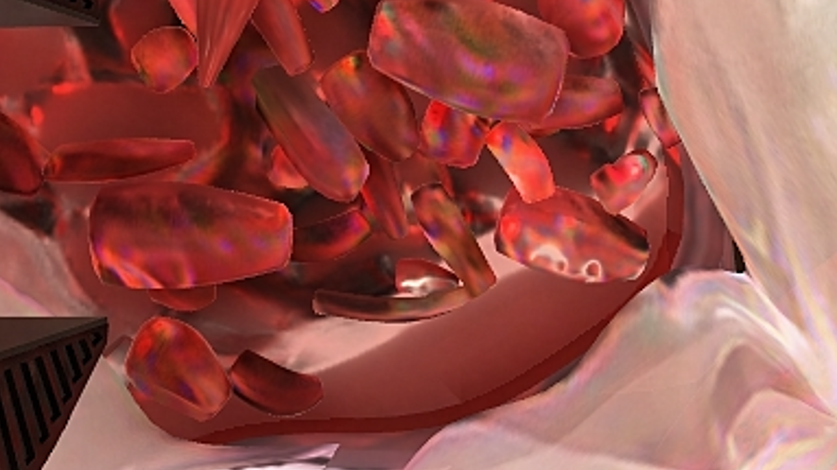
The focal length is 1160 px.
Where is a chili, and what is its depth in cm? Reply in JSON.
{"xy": [204, 252], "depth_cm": 24.5}
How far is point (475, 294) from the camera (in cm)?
26.5
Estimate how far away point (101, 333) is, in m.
0.200
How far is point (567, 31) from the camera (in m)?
0.250
